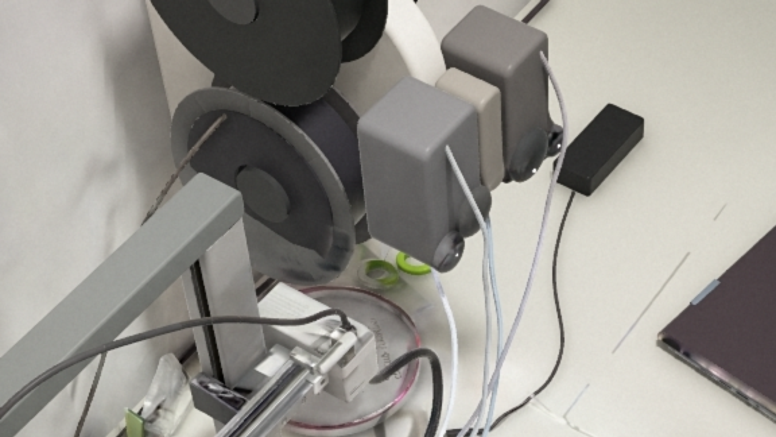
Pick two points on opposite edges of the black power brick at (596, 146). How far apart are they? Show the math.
True size: about 5.1 cm
Endpoints: (580, 132), (617, 165)
Size in pixels = sqrt((617 - 580)^2 + (165 - 132)^2) = 50 px
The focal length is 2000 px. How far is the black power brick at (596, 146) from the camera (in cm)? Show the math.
Distance from the camera = focal length * true size / size in pixels = 2000 * 5.1 / 50 = 204.0 cm
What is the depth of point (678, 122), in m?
2.109
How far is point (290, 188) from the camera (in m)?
1.585
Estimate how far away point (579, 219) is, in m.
2.030
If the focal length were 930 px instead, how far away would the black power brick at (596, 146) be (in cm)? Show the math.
Distance from the camera = focal length * true size / size in pixels = 930 * 5.1 / 50 = 94.9 cm
